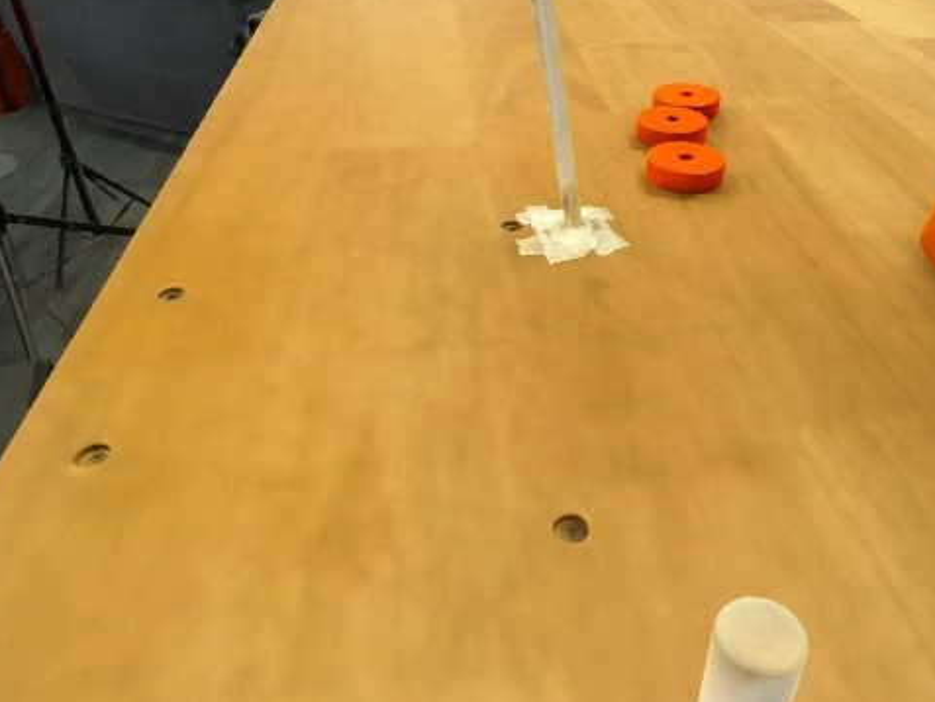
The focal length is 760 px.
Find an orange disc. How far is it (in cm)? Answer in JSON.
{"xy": [692, 100], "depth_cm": 40.8}
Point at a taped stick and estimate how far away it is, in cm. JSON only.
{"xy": [563, 230], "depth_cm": 31.0}
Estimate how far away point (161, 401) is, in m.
0.23
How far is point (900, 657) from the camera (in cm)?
16.6
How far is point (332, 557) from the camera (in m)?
0.18
